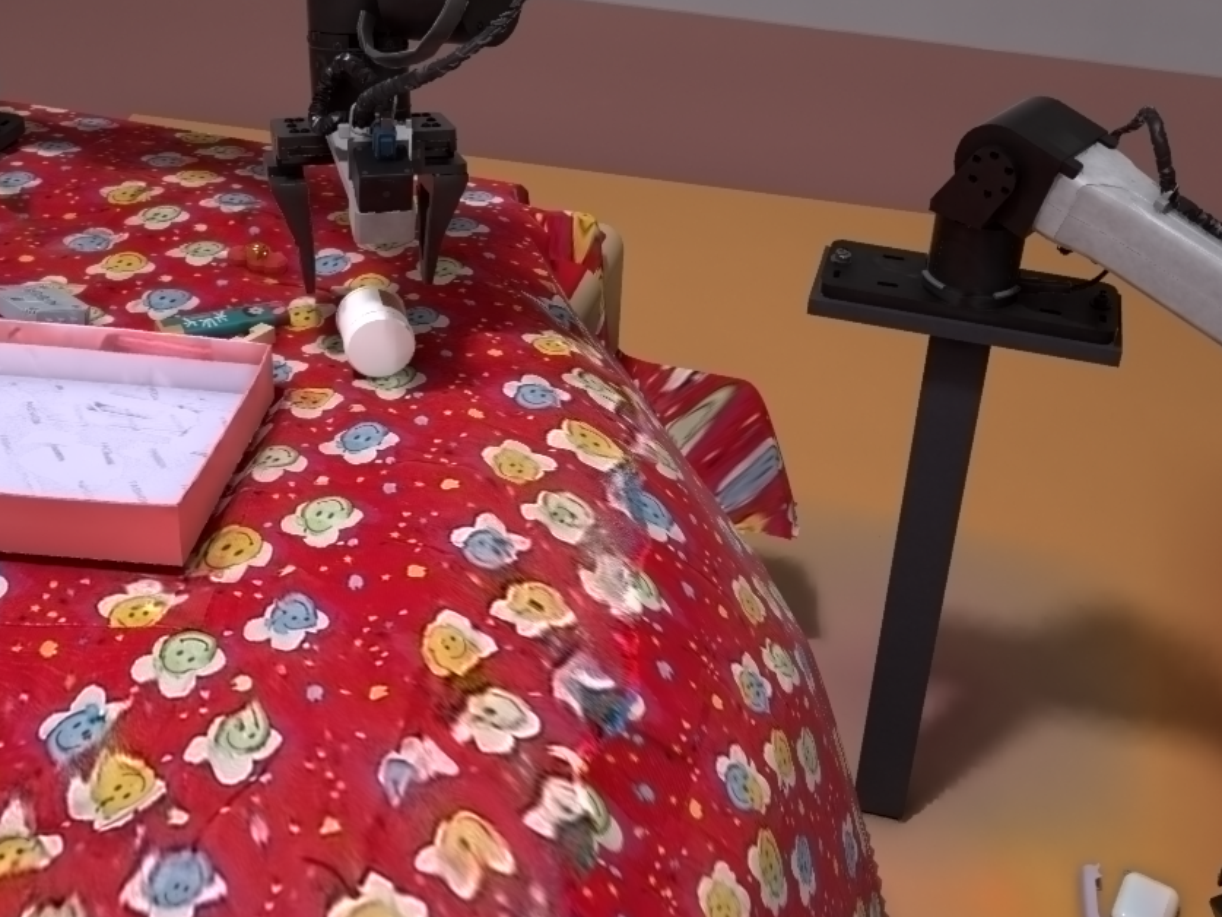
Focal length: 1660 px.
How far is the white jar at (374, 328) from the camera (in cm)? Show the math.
Actual size: about 5.8 cm
Endpoints: (360, 287), (390, 375)
Size in the image = sqrt((390 - 360)^2 + (375 - 287)^2) = 93 px
Depth = focal length * actual size / size in the image = 1660 * 5.8 / 93 = 103.5 cm
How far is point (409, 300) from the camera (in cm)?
109.4
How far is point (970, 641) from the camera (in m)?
1.54
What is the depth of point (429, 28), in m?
0.91
